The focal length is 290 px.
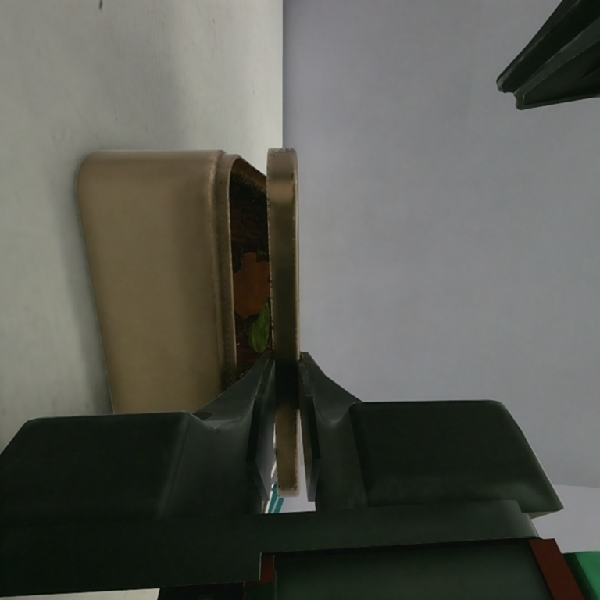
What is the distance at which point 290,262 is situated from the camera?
0.395ft

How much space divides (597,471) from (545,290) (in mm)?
554

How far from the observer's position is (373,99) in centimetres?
64.2

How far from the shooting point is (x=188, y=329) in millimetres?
126

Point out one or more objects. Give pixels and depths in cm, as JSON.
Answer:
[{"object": "beige box lid", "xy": [289, 414], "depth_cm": 14.0}]

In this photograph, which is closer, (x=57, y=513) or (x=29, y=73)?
(x=57, y=513)

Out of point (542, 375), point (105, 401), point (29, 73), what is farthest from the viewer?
point (542, 375)

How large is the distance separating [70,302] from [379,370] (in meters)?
0.761

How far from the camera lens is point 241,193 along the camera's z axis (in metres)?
0.197

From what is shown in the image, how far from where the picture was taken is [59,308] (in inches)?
4.39

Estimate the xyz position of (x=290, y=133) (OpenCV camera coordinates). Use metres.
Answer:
(-0.022, -0.381, 0.672)

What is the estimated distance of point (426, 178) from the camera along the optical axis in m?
0.669

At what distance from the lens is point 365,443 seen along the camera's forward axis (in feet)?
0.115

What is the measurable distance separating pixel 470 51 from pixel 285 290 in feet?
2.585

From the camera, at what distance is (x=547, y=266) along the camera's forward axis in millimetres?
692

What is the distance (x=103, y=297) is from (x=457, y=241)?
0.743 meters

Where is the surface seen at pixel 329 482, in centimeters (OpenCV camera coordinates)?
(0.6, 4.0, 6.4)

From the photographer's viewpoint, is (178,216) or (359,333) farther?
(359,333)
